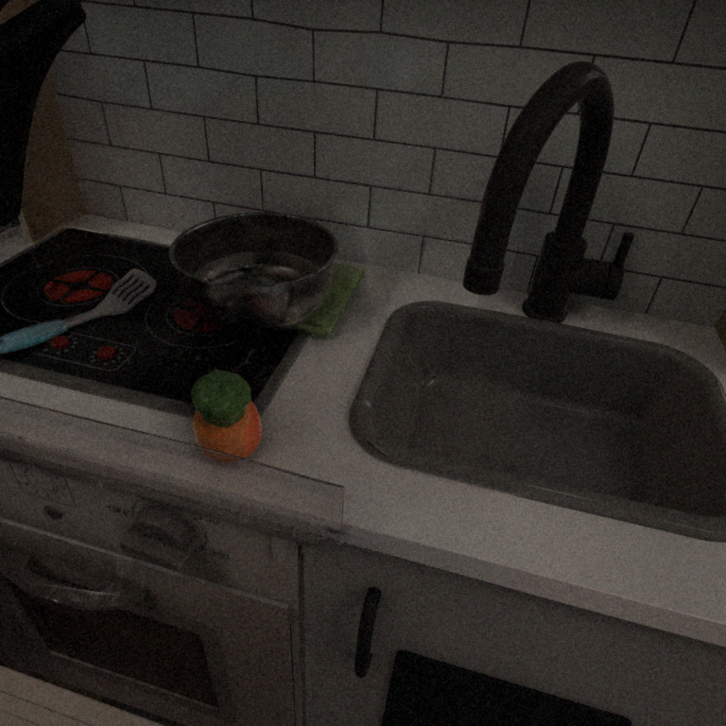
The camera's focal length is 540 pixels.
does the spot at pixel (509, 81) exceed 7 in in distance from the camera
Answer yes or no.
Yes.
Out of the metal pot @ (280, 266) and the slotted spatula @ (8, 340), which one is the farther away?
The metal pot.
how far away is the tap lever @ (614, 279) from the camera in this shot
16.3 in.
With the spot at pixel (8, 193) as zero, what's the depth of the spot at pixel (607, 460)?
4.5 in.
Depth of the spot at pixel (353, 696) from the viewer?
16.8 in.
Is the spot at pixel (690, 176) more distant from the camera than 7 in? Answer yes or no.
Yes.
